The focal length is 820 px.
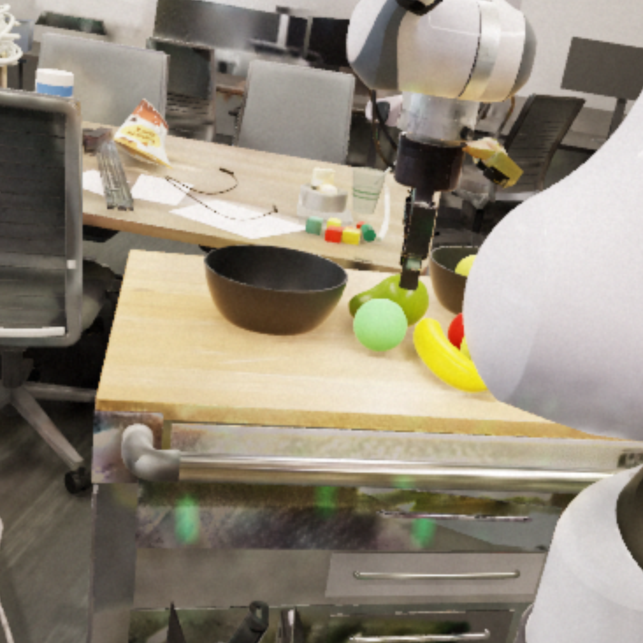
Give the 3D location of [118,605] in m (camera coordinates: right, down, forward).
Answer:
(-0.208, 0.291, 0.842)

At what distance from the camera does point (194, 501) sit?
774 millimetres

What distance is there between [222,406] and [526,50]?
443 millimetres

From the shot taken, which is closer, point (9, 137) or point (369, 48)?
point (369, 48)

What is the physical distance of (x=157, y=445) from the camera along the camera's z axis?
2.497 feet

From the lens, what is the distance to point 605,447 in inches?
33.01

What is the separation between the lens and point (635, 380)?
0.320 m

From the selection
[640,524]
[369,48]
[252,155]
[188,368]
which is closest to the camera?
[640,524]

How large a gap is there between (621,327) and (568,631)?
17.2 centimetres

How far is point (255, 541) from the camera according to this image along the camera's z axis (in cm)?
79.6

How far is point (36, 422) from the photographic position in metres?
2.134

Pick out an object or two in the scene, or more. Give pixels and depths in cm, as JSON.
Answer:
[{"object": "yellow banana", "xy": [427, 338], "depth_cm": 90.2}, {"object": "black bowl", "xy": [241, 276], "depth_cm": 103.0}, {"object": "green ball", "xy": [376, 331], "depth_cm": 89.5}, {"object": "chips bag", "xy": [136, 141], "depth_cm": 239.4}]

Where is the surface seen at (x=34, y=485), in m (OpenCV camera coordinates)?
(-0.727, 0.416, 2.092)

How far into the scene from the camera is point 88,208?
6.332 feet

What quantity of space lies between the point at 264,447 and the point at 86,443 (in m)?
1.659

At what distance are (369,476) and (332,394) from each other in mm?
109

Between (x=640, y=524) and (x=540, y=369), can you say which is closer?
(x=540, y=369)

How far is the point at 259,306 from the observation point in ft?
2.947
